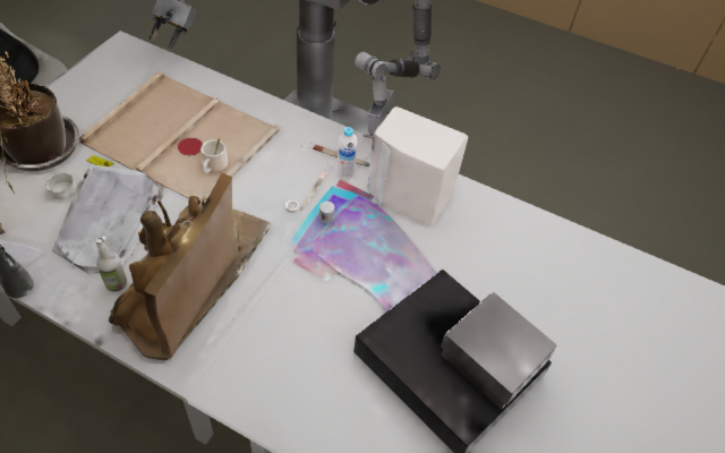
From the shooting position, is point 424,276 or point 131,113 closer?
point 424,276

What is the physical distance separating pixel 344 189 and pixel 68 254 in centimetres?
90.8

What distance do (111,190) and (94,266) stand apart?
30.6cm

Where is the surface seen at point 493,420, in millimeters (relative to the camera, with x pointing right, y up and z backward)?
(339, -504, -1732)

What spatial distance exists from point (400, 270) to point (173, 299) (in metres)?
0.718

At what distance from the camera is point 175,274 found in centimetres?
167.5

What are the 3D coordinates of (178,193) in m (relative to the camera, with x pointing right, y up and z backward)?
(-0.621, 0.113, -2.257)

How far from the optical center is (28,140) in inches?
85.54

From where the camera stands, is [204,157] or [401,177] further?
[204,157]

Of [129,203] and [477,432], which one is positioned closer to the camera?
[477,432]

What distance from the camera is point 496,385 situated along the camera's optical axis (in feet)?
5.542

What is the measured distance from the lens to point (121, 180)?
2.249 m

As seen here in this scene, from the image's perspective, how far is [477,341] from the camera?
1.744 meters

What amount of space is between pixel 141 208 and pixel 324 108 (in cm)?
102.9

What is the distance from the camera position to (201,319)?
1.951 meters

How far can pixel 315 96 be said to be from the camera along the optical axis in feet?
9.353

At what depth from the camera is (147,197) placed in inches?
87.27
